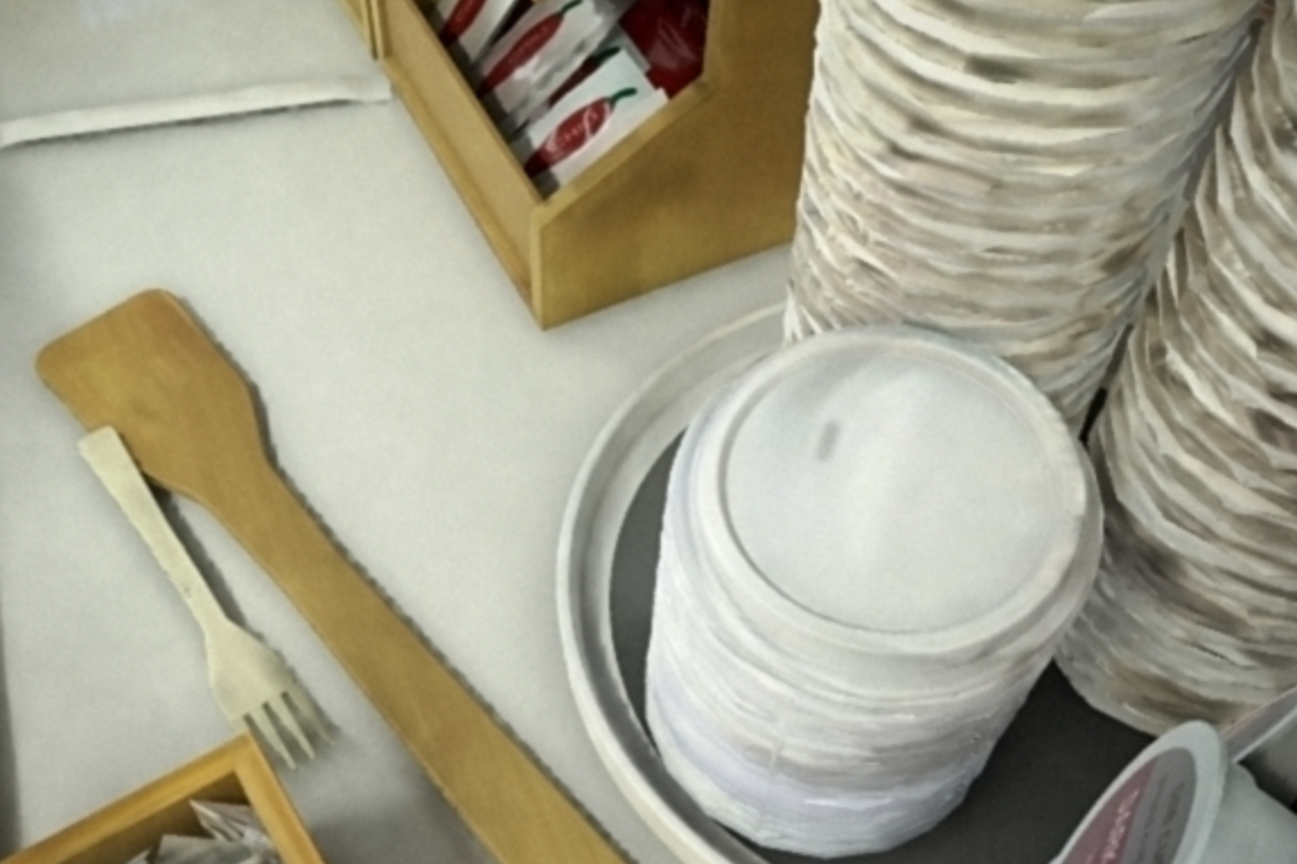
Across, is the white lid at (862, 454) bigger than 20 cm? (yes/no) Answer: No.
How far away from the viewer does the wooden utensil at (152, 377) sit? No need to be exact. Answer: 49 cm.
I need the actual distance from the white lid at (862, 454) to the wooden utensil at (152, 377), not the on-screen one. No need to be exact. Answer: 27 cm.
Need depth of the white lid at (862, 454) from the camera. No need to be exact. Answer: 32 cm.
